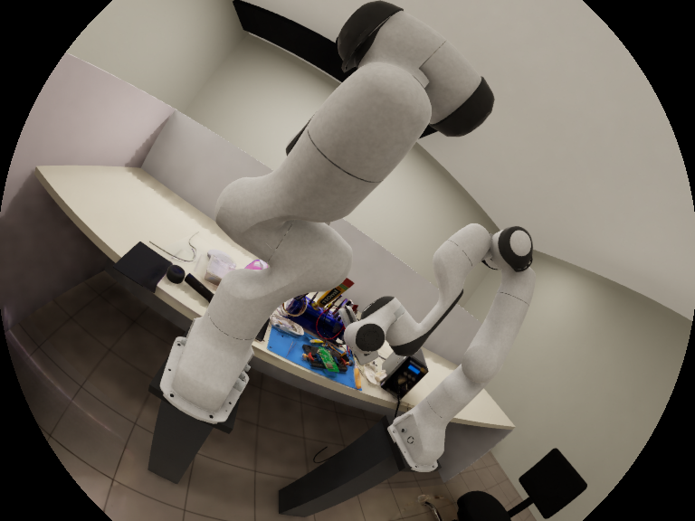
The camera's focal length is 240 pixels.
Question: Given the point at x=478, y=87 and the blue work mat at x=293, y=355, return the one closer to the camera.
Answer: The point at x=478, y=87.

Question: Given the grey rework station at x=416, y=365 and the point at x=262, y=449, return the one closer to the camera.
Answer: The grey rework station at x=416, y=365.

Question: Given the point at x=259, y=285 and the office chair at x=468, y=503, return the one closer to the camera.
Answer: The point at x=259, y=285.

